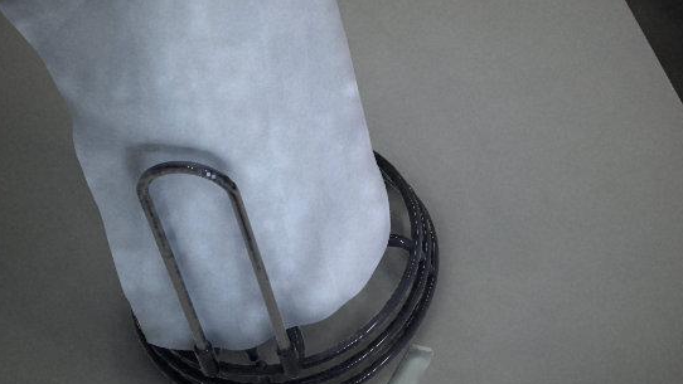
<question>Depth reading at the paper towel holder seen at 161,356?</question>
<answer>I'd say 106.1 cm.</answer>
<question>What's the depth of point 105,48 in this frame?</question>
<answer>Close to 84.6 cm.</answer>
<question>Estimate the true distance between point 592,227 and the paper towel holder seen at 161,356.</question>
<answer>23.6 cm</answer>
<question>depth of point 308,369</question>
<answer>Point 308,369 sits about 106.5 cm away.</answer>
